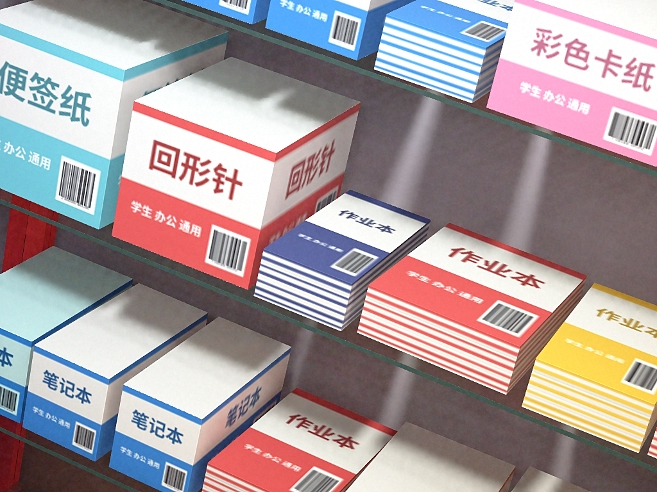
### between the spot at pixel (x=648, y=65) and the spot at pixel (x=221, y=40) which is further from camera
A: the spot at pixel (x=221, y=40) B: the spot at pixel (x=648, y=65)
A: the spot at pixel (x=221, y=40)

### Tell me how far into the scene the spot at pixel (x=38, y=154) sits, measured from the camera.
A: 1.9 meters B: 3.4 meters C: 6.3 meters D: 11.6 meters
A: 1.9 meters

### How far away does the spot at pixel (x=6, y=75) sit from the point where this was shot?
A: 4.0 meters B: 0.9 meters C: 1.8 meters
C: 1.8 meters

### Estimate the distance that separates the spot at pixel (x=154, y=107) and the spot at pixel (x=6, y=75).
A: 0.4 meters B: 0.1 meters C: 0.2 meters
C: 0.2 meters

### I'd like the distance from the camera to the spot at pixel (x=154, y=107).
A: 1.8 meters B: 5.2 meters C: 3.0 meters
A: 1.8 meters

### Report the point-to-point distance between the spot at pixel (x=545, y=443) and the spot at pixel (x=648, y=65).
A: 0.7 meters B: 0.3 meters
A: 0.7 meters

